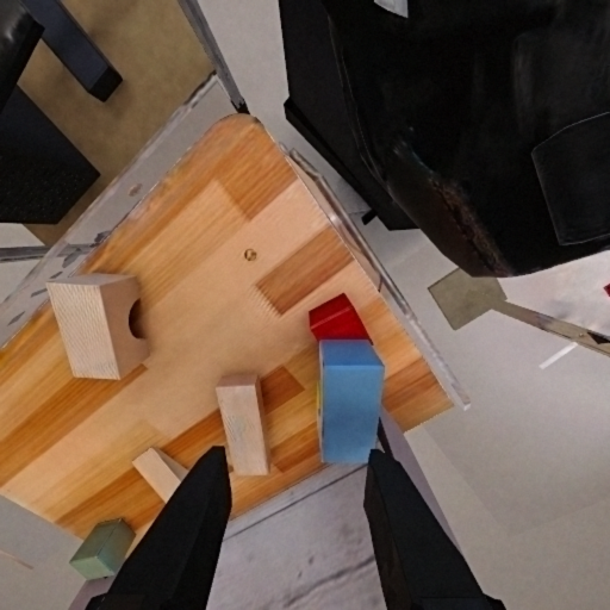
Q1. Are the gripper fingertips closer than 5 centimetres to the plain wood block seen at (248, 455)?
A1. nope

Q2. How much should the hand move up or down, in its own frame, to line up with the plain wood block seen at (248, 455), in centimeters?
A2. down 8.1

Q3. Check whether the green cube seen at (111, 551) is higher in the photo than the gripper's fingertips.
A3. nope

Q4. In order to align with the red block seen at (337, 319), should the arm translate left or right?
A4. right

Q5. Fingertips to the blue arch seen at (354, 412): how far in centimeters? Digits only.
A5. 3.8

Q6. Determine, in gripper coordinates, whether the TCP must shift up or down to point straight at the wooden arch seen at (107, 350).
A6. up

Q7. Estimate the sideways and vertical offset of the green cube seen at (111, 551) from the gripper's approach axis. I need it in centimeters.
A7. left 17.9, down 19.4

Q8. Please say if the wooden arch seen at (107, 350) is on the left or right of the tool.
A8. left

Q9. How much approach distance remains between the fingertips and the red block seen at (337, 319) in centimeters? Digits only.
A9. 5.5

